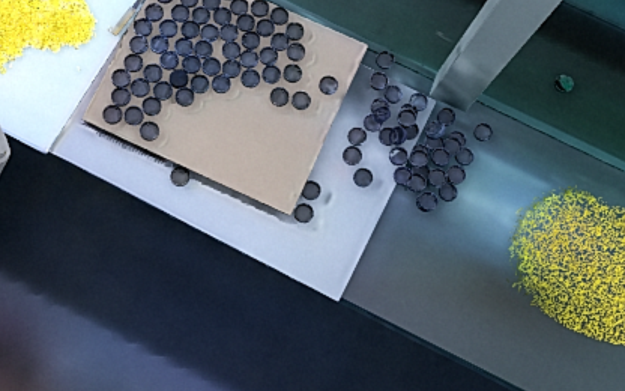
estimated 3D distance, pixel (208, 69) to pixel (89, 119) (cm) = 20
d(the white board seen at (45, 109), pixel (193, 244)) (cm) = 75
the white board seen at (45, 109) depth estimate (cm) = 123
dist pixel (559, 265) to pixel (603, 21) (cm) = 44
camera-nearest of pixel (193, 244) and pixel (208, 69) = pixel (208, 69)
